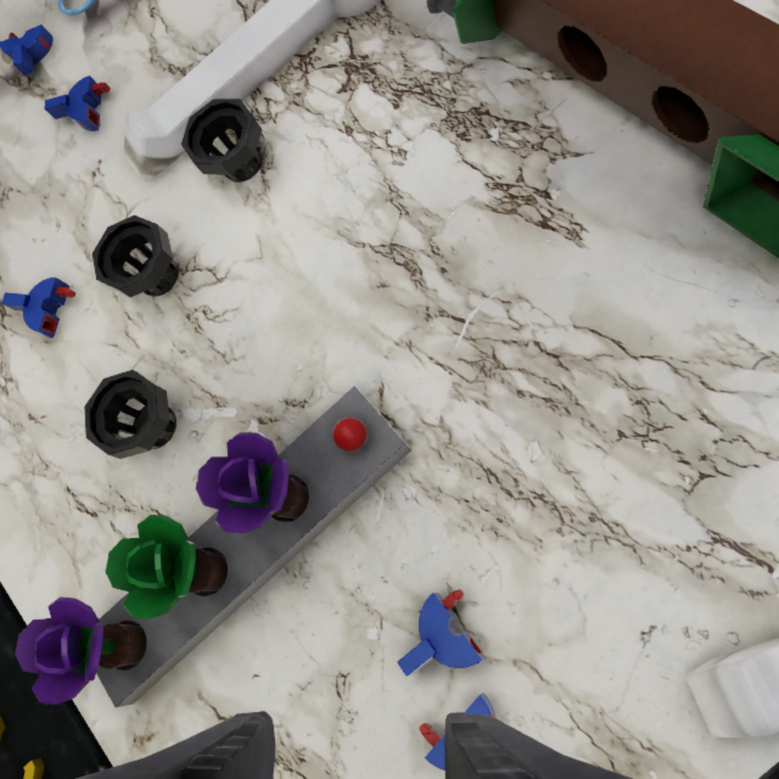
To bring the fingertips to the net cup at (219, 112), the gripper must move 10.2 cm to the left, 5.5 cm up and 40.5 cm forward.
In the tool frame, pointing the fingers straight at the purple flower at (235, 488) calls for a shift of 6.8 cm to the left and 9.5 cm down.
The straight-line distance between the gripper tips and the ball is 26.1 cm.
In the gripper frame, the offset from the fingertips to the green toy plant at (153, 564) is 10.8 cm to the left, 13.0 cm down and 19.6 cm forward.
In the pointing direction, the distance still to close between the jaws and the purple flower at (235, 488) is 20.7 cm.
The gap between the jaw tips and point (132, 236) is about 39.7 cm.
